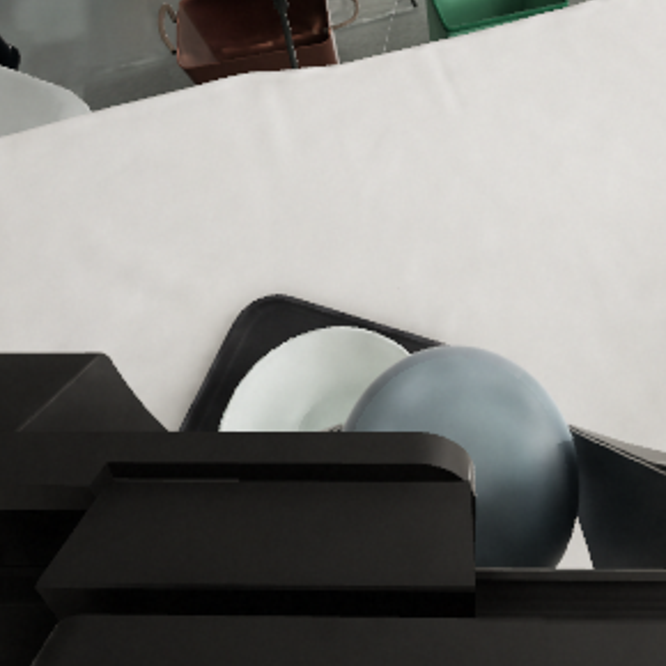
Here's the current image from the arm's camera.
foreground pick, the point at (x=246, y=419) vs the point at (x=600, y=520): the point at (x=600, y=520)
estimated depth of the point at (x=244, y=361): 350 millimetres
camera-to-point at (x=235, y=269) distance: 373 millimetres
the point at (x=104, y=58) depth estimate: 1521 millimetres
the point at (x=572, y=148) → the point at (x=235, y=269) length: 287 millimetres
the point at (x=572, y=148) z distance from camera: 328 millimetres
